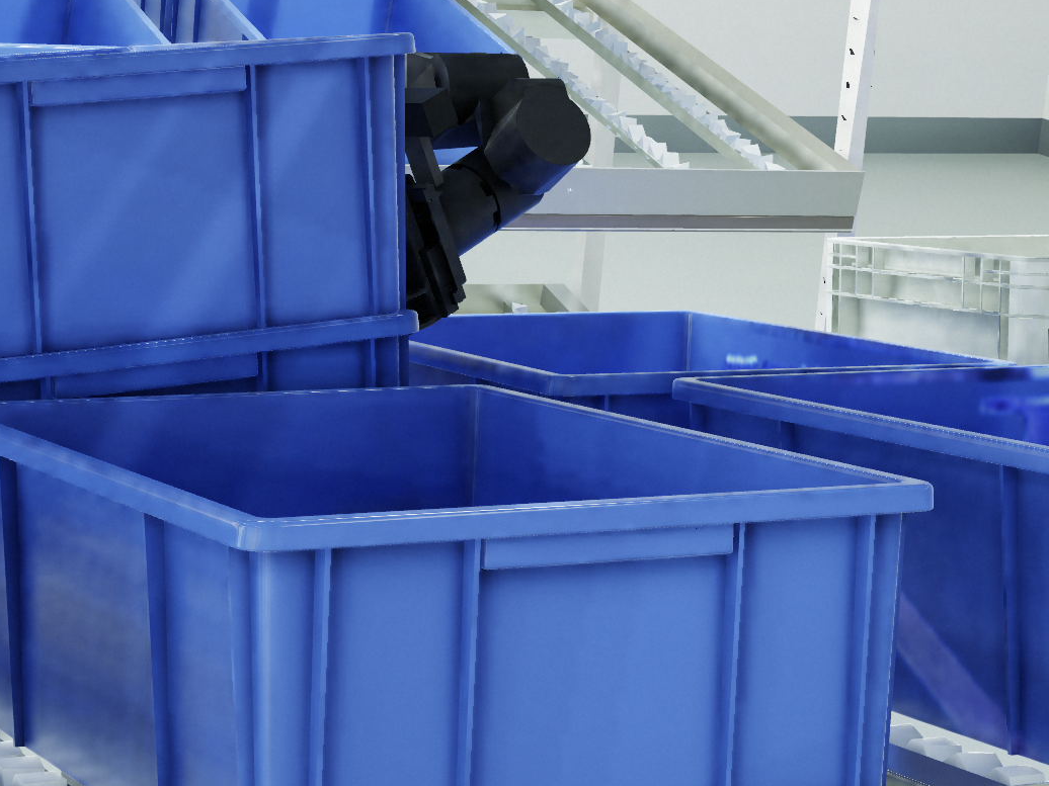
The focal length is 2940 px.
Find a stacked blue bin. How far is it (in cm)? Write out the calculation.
Position in the image: (245, 161)
Edge pixels: (74, 50), (95, 346)
Size in pixels = √((95 - 74)² + (346 - 50)²) = 297 px
True size ≈ 18.0 cm
Distance from the camera = focal length × true size / size in pixels = 2940 × 18.0 / 297 = 178.2 cm
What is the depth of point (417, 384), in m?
2.18
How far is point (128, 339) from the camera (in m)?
1.78
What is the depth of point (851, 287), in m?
2.55
